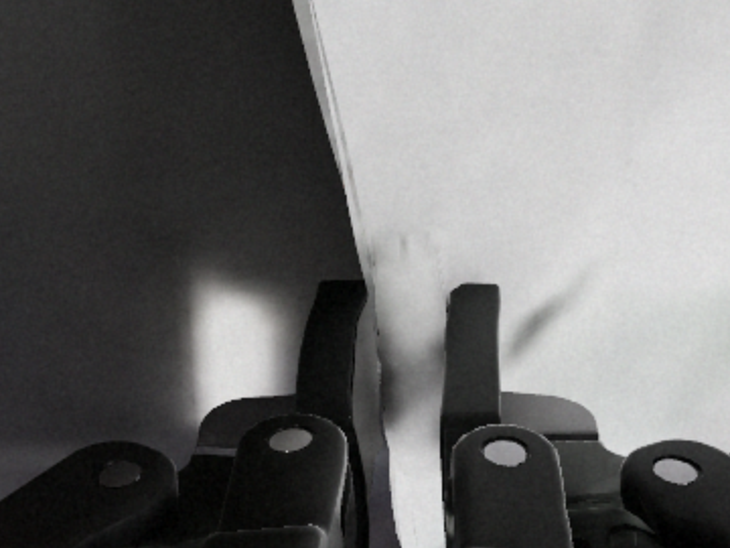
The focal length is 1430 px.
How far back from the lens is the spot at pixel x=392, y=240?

0.189 metres, roughly.

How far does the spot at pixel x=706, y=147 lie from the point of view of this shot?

I'd say 0.217 metres.

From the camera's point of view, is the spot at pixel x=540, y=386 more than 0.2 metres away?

yes

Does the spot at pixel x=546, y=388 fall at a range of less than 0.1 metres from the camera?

no

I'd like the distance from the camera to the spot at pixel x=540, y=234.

The camera is 0.212 metres from the spot at pixel x=540, y=234.

